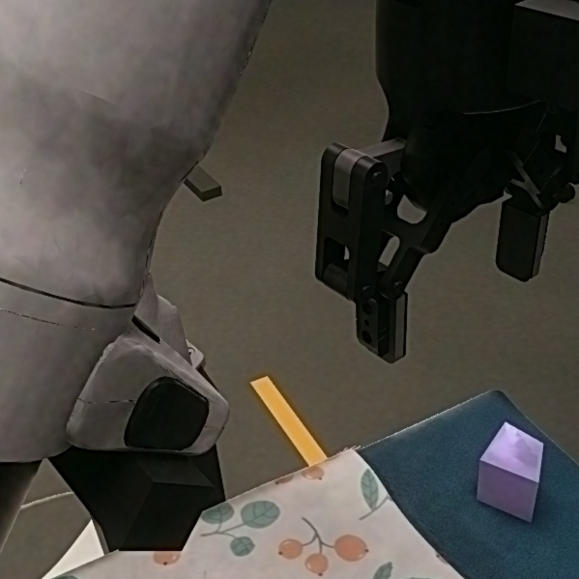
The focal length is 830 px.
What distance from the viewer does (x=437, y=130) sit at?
12.99 inches

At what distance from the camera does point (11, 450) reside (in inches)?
7.96

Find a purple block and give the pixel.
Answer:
(505, 489)

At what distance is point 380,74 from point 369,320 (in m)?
0.100

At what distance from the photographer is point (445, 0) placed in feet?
0.976

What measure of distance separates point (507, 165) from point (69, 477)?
0.225 metres

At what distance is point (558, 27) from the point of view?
25.4 cm

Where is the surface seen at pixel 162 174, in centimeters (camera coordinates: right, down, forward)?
(-3.0, -2.7, 20.4)

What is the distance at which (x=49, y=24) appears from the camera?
0.174 metres

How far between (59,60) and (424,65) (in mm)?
169

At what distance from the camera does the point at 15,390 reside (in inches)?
7.70

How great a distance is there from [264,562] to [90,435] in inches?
19.66

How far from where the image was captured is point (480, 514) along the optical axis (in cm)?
71.6

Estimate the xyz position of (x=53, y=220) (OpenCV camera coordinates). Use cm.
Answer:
(-5.3, -1.5, 18.9)

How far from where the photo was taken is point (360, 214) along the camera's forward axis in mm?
320
